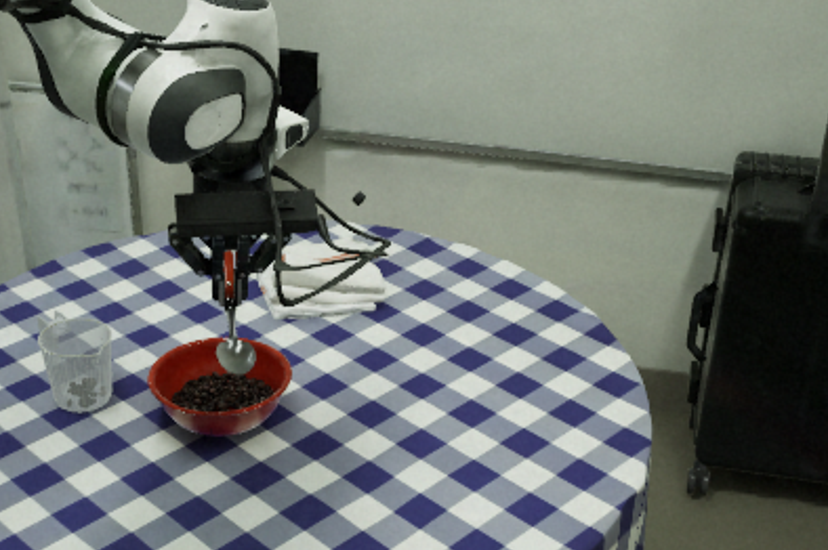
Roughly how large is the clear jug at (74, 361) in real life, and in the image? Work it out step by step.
Physical size ≈ 11.0 cm
Endpoints: (74, 319), (74, 410)
Size in pixels = 410 - 319 = 91 px
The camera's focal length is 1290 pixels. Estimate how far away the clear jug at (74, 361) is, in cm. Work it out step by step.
Distance = focal length × physical size / size in pixels = 1290 × 11.0 / 91 = 155.9 cm
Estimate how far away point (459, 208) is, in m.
2.703
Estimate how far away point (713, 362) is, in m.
2.423
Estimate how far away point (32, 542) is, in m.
1.309
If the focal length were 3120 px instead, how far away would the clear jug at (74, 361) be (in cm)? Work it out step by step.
Distance = focal length × physical size / size in pixels = 3120 × 11.0 / 91 = 377.1 cm
